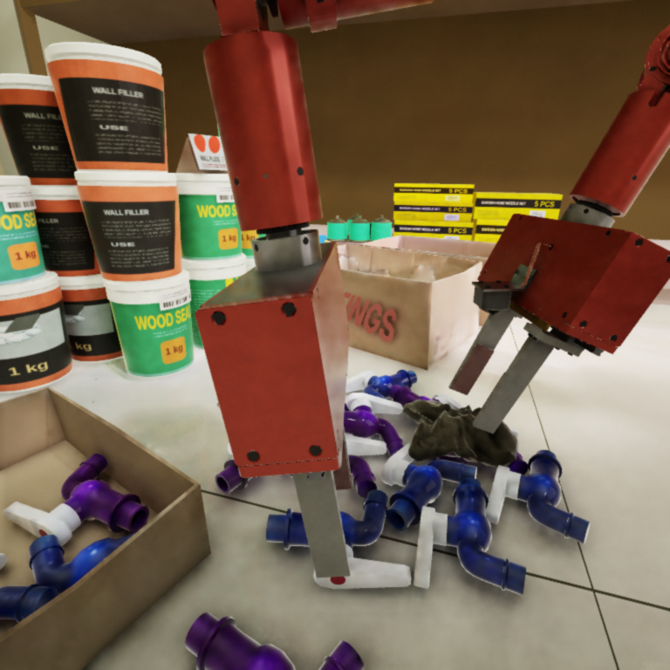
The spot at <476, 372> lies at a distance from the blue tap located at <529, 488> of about 118 mm.
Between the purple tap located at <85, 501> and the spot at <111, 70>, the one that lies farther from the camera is the spot at <111, 70>.
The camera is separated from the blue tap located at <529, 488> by 327 mm.
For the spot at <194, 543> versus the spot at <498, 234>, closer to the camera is the spot at <194, 543>.
